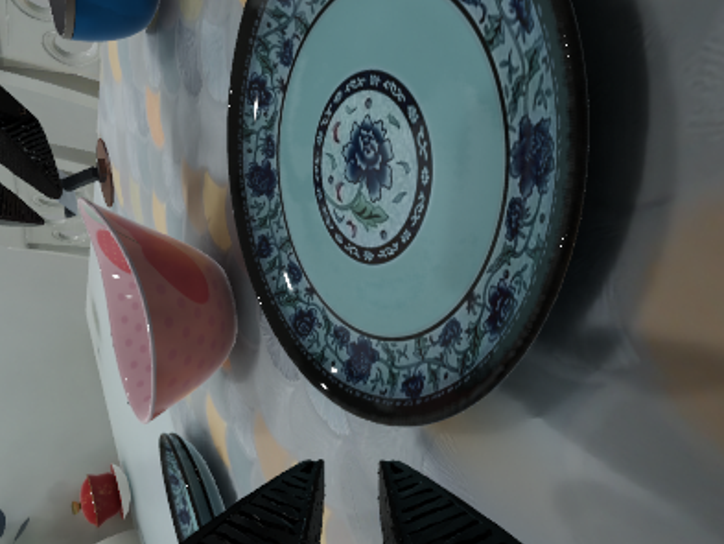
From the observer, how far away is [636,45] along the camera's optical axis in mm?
98

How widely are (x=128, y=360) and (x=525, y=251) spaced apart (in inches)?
12.82

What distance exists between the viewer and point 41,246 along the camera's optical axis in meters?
1.016

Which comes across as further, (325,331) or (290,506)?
(325,331)

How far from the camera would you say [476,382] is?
0.122m

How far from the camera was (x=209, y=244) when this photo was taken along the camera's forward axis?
0.328 m

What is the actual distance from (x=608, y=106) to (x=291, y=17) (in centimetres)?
13.2

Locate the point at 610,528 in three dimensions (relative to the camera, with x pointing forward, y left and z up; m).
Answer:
(0.119, -0.064, -0.066)

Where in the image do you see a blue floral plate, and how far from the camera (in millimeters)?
(177, 478), 474 millimeters

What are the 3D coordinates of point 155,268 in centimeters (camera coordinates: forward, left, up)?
(25.1, 11.7, 0.2)

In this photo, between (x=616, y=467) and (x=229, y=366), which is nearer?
(x=616, y=467)

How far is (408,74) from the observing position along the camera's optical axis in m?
0.144

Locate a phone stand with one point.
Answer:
(70,181)

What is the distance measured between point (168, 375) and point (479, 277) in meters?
0.198

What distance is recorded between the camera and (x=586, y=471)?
0.122 m

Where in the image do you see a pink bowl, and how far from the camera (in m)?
(157, 277), 0.249 m

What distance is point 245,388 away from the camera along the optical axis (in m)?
0.313

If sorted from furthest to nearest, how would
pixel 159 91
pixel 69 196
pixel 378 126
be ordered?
pixel 69 196
pixel 159 91
pixel 378 126

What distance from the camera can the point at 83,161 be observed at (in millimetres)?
787

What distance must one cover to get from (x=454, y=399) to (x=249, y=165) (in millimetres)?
154

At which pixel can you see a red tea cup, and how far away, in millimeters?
(100, 485), 909 millimeters
